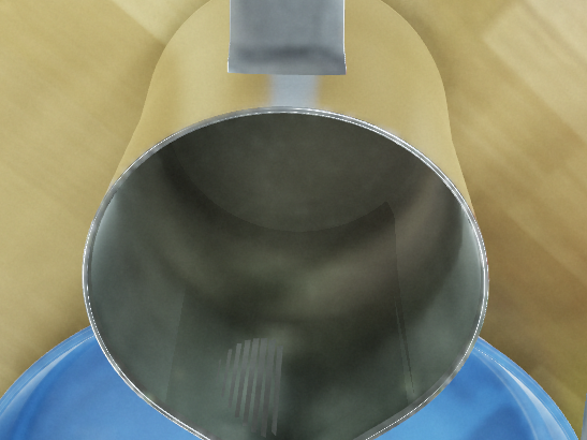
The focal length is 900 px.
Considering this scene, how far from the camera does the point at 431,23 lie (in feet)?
0.694

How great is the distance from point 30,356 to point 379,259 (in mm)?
111

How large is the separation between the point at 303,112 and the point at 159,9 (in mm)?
91

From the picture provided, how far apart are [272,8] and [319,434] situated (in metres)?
0.085

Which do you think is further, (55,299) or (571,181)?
(55,299)

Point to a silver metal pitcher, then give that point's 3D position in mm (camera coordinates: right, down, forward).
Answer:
(280, 178), at (-3, -11, 231)

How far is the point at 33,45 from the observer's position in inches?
8.55

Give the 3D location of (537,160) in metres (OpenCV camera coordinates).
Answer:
(0.062, -0.015, 0.228)

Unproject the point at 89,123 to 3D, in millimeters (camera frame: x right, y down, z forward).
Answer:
(-51, -24, 227)

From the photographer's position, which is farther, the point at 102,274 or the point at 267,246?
the point at 267,246

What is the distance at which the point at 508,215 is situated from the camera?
0.236 meters

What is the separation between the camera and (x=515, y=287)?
0.246 metres

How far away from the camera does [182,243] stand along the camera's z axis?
208mm

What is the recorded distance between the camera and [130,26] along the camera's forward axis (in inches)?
8.43

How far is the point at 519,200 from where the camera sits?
0.233 metres

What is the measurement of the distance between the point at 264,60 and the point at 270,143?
0.094 meters

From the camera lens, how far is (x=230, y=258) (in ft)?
0.718

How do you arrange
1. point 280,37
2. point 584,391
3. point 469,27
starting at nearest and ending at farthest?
point 280,37
point 469,27
point 584,391
